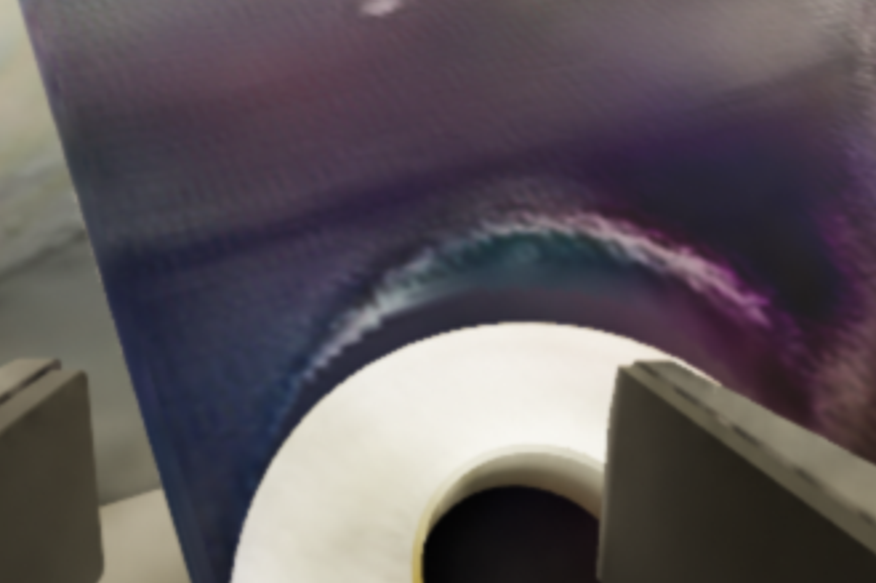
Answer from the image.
<question>Distance the end effector must still advance to come level with the point at 549,190 in mm?</question>
<answer>104</answer>
<question>I need to point straight at the point at 549,190. How much left/right, how much up/down in mm?</question>
<answer>right: 49 / up: 26</answer>
<question>How far does the hand need to go straight ahead to be even with the point at 232,403 in mm?</question>
<answer>61</answer>
<question>How far must I translate sideways so my jaws align with the point at 232,403 in mm?</question>
<answer>left: 23</answer>
